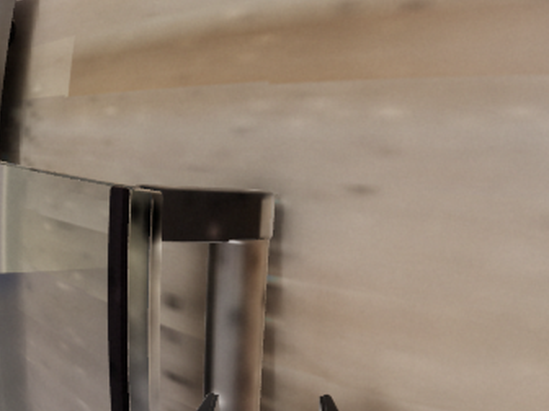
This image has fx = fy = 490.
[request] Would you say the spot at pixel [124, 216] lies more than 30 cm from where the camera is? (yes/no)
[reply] No.
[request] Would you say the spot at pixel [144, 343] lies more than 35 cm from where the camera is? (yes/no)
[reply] No.
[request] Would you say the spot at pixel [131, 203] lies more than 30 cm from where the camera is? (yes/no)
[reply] No.
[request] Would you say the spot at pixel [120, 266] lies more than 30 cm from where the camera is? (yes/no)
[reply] No.
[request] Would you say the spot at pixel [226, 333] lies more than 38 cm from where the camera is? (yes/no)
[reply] No.
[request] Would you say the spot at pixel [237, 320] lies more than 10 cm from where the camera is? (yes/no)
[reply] Yes.
